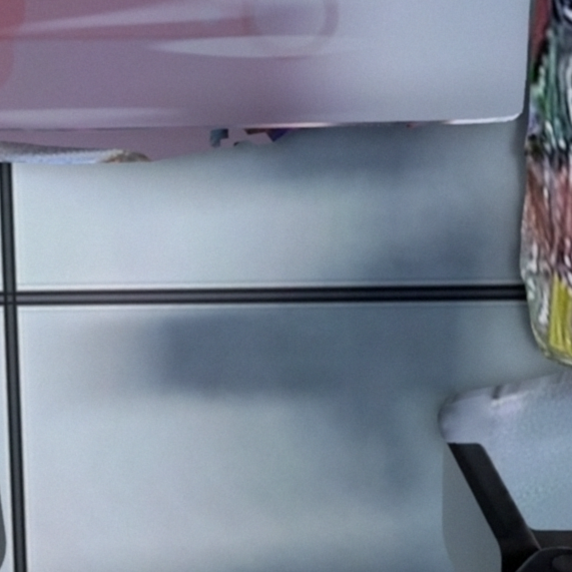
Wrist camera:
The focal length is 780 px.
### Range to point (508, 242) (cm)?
30.7 cm

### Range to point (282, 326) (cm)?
30.9 cm

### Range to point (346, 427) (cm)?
31.2 cm

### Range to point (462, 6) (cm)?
27.1 cm

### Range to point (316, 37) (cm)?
27.0 cm

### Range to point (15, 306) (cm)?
30.8 cm

